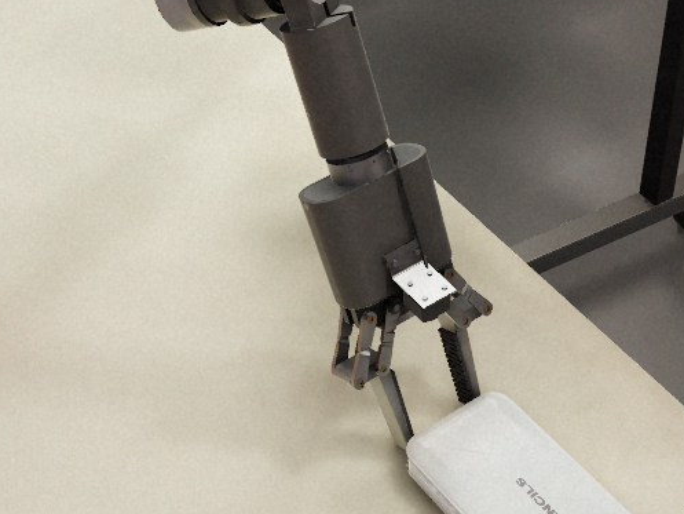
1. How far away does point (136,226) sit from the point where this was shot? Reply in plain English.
From the viewpoint of this photo, point (136,226) is 110.8 cm away.
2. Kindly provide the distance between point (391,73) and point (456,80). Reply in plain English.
Straight-line distance, point (391,73) to point (456,80): 12.6 cm.
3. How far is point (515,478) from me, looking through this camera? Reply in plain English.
The estimated depth of point (515,478) from the camera is 87.6 cm.
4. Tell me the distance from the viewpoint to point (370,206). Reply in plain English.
From the lens, point (370,206) is about 84.4 cm away.
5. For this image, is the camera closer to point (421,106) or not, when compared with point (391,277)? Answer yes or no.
No
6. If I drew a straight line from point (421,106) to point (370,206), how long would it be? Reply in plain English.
Straight-line distance, point (421,106) to point (370,206): 160.3 cm.
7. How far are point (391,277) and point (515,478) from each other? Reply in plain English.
The estimated distance from point (515,478) to point (391,277) is 15.9 cm.
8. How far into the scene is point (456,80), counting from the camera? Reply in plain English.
The camera depth at point (456,80) is 247.4 cm.
